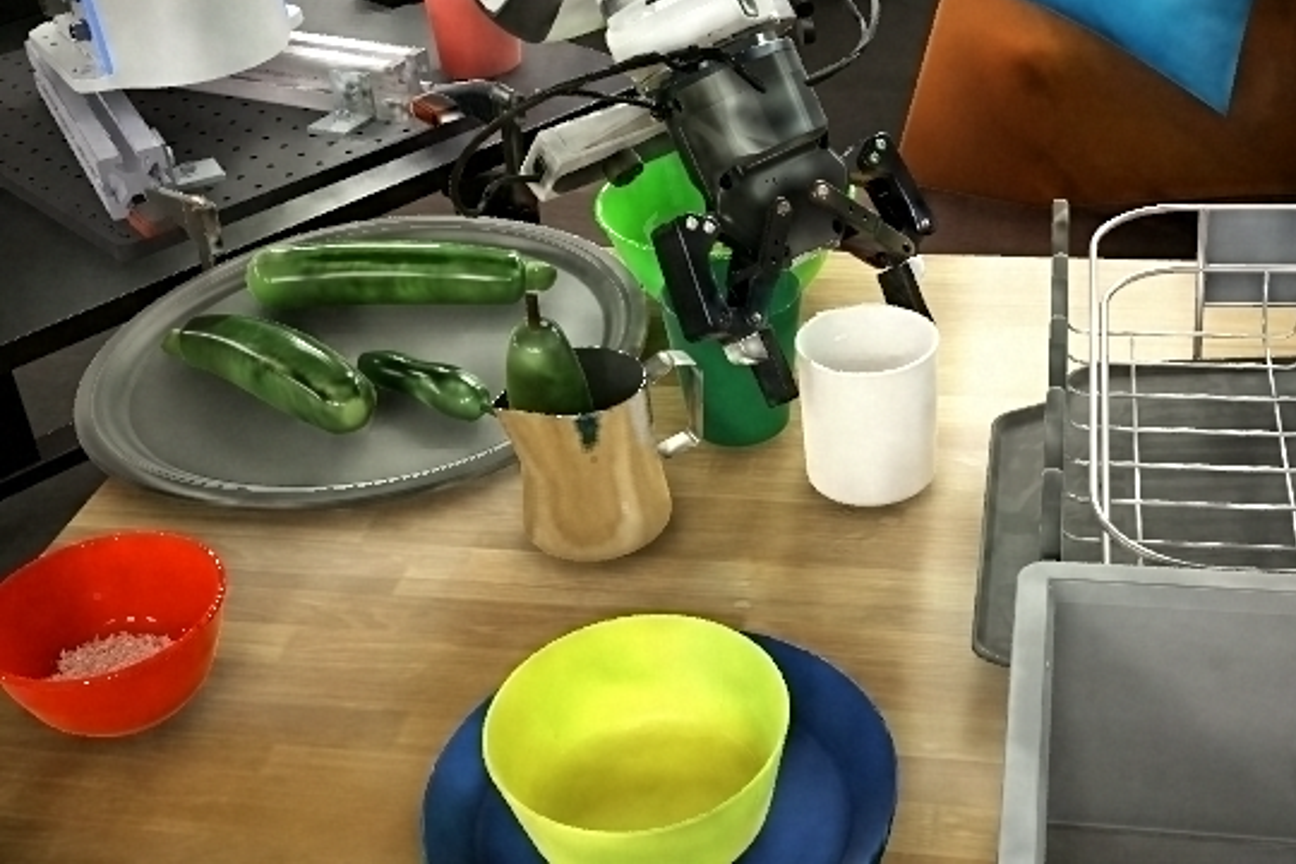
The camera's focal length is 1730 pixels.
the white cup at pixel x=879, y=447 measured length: 10.4 centimeters.
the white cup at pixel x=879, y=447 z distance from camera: 85.8 centimeters.
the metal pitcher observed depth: 83.6 centimeters.
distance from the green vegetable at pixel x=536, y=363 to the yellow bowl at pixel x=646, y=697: 17.0 centimeters.
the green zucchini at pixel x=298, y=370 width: 4.4 centimeters.
